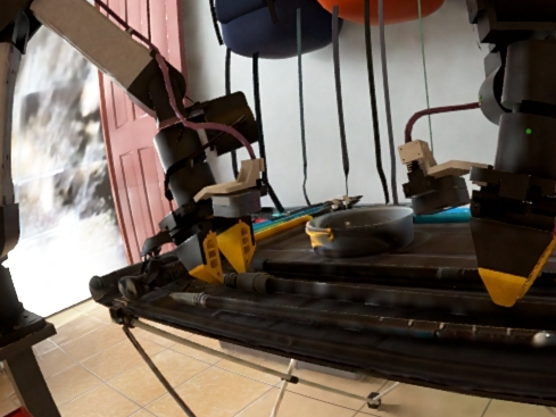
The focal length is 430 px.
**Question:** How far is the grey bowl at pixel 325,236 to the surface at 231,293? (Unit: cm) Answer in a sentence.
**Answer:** The 3D distance between the grey bowl at pixel 325,236 and the surface at 231,293 comes to 14.3 centimetres.

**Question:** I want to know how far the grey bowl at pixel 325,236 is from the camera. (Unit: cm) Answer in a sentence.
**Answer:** In this image, the depth of the grey bowl at pixel 325,236 is roughly 55.1 centimetres.

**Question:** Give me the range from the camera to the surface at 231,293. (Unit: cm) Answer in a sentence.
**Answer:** From the viewpoint of this photo, the surface at 231,293 is 50.1 centimetres away.

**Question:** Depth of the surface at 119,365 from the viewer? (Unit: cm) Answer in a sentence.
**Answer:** Looking through the camera, the surface at 119,365 is about 152.3 centimetres away.

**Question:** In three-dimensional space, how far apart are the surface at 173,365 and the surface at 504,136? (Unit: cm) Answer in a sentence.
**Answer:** In the real scene, the surface at 173,365 and the surface at 504,136 are separated by 142.9 centimetres, point to point.

